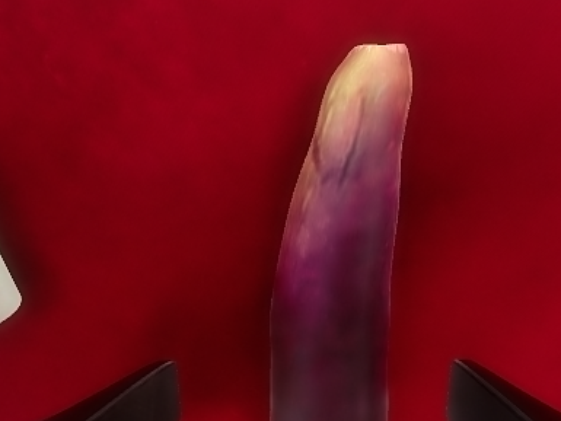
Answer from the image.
Input: From where this photo was taken, how far away is the spot at pixel 110,50? Round it.
Output: Close to 12 cm.
Input: which is nearer, the purple eggplant near 332,260 or the spot at pixel 105,115
Output: The purple eggplant near 332,260 is the nearer one.
Input: What is the Euclidean distance between the spot at pixel 104,225 and the purple eggplant near 332,260? Round it.
Output: Approximately 9 cm.
Input: How far are the spot at pixel 417,82 and the spot at pixel 110,50 from each other? Round it.
Output: 9 cm or so.
Input: Roughly how much farther back than the spot at pixel 478,376 is the spot at pixel 95,328? Round it.
Output: The spot at pixel 95,328 is farther by 7 cm.
